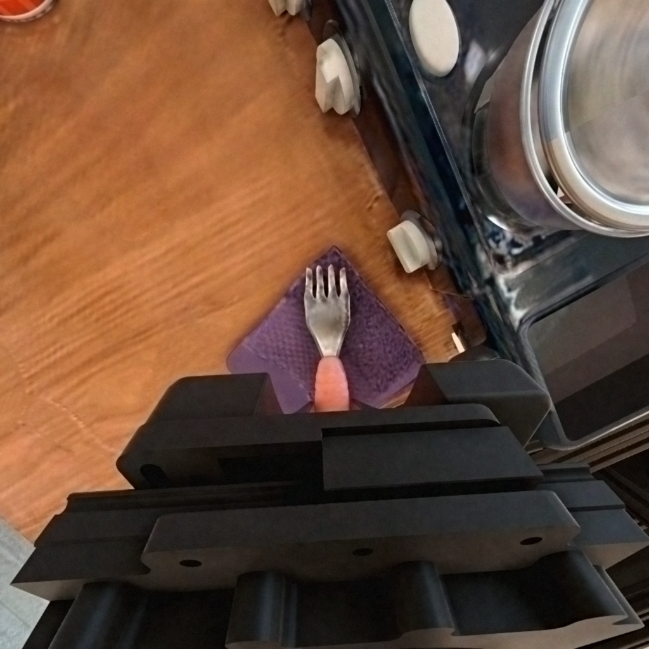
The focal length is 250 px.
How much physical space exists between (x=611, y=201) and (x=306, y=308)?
0.13 metres

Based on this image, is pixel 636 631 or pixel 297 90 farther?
pixel 636 631

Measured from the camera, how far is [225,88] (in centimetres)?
14.1

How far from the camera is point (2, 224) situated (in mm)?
152

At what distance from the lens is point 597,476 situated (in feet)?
0.90

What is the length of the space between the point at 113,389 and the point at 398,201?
23.2cm

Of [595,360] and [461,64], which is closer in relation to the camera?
[461,64]

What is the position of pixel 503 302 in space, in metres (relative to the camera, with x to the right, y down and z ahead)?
(0.096, -0.012, 0.135)

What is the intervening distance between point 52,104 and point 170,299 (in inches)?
4.66

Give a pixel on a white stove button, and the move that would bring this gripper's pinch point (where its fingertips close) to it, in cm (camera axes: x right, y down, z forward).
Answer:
(435, 51), offset (4.2, -16.5, -5.4)

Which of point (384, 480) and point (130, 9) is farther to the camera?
point (130, 9)

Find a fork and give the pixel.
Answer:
(328, 385)

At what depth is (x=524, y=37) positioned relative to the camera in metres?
0.09

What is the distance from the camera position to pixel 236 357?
0.548 feet

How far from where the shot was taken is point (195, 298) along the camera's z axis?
16.8 cm

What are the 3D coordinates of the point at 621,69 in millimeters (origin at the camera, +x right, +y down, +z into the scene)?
(89, -77, 75)

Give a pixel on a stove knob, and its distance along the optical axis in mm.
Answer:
(329, 58), 114 mm

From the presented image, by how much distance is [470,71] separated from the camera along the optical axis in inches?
4.34

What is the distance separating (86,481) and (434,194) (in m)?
0.32

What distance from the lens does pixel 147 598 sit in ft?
0.11
